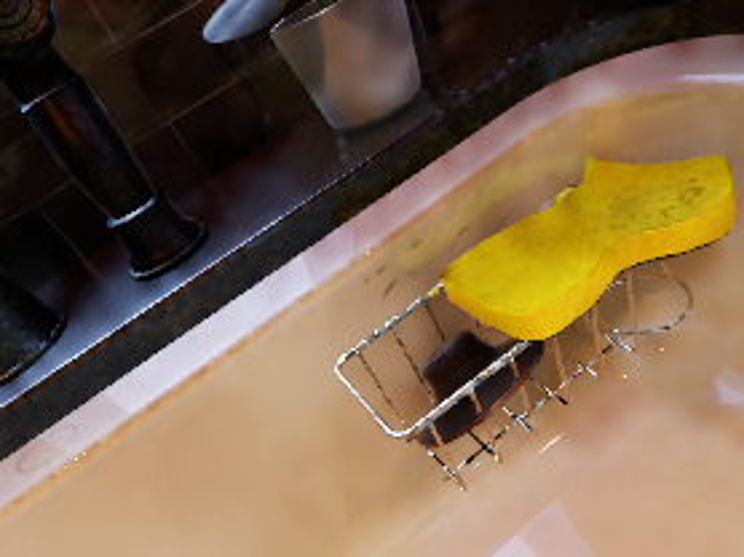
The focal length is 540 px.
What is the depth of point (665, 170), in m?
0.257
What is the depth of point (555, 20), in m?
0.312
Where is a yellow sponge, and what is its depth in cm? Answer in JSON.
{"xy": [699, 194], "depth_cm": 23.0}
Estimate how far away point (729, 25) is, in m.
0.250
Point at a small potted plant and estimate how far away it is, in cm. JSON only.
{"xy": [327, 54], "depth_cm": 28.4}
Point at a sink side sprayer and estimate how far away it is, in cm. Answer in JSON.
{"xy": [12, 22], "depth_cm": 20.1}
